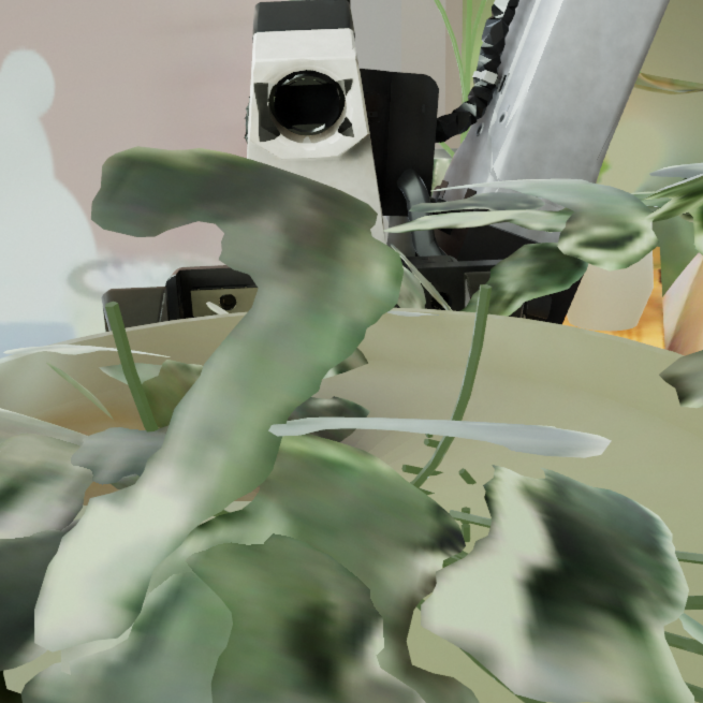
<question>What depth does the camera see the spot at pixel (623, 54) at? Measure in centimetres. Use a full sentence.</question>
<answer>The spot at pixel (623, 54) sits 34.8 cm from the camera.</answer>
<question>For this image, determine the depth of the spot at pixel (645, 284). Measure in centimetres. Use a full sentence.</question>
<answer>In this image, the depth of the spot at pixel (645, 284) is roughly 84.1 cm.</answer>
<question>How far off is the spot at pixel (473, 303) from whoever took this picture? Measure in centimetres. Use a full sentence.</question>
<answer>The camera's distance to the spot at pixel (473, 303) comes out to 20.9 cm.</answer>
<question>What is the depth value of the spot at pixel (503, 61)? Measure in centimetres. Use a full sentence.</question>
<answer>The camera's distance to the spot at pixel (503, 61) comes out to 36.4 cm.</answer>
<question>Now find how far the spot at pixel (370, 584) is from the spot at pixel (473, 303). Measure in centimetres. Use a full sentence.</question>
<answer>The vector from the spot at pixel (473, 303) to the spot at pixel (370, 584) has a length of 14.0 cm.</answer>
